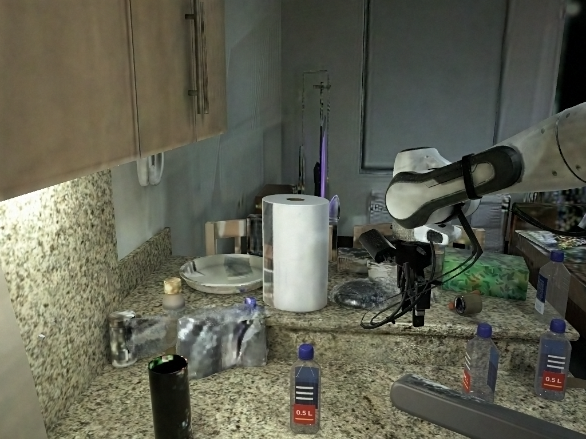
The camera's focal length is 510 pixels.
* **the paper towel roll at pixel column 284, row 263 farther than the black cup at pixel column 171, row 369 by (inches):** 11.1
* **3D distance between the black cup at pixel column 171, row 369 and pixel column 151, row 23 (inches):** 25.8
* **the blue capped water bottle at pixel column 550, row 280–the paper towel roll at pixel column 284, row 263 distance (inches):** 25.7
